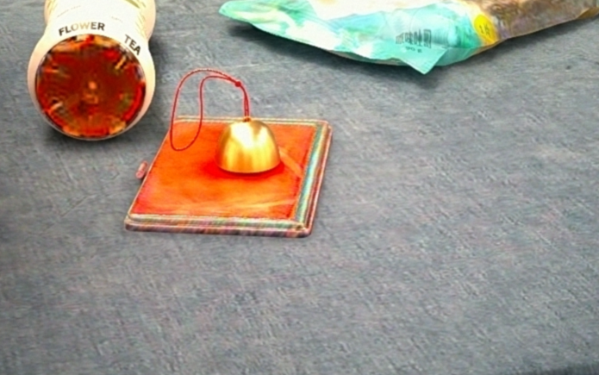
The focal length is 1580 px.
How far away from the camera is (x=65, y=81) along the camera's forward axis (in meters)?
0.77

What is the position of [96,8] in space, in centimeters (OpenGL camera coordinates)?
(-10.3, 9.1, -79.8)

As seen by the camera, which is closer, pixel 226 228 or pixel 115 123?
pixel 226 228

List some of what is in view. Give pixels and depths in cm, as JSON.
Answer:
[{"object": "small gold bell", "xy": [257, 147], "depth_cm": 72.9}, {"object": "white bottle", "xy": [102, 51], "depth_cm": 76.3}]

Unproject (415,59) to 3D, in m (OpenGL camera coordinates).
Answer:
(0.064, 0.070, -0.869)

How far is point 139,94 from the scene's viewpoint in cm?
77.3

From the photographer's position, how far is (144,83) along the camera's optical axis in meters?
0.77

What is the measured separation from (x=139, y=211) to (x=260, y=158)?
0.221 ft

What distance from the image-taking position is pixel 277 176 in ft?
2.40

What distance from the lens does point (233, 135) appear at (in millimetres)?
730

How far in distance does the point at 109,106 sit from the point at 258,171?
94mm

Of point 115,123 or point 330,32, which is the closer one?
point 115,123

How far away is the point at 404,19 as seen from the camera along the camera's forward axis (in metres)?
0.88

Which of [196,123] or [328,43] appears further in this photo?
[328,43]

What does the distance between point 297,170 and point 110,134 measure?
103 mm

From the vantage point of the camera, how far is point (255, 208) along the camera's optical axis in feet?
2.29

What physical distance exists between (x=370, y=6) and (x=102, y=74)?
186mm

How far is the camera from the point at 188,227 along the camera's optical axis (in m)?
0.69
